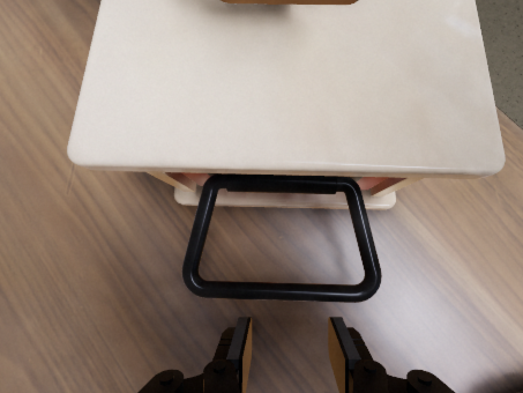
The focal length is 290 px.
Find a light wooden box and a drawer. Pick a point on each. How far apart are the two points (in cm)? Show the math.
Light wooden box: at (180, 52), depth ≈ 11.0 cm
Drawer: at (356, 295), depth ≈ 14.7 cm
Offset across the image ≈ 13.1 cm
Depth offset = 14.7 − 11.0 = 3.7 cm
Distance = √(offset across the image² + depth offset²) = √(13.1² + 3.7²) = 13.6 cm
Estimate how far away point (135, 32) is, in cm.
11.2
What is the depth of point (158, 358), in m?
0.180
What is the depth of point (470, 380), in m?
0.176
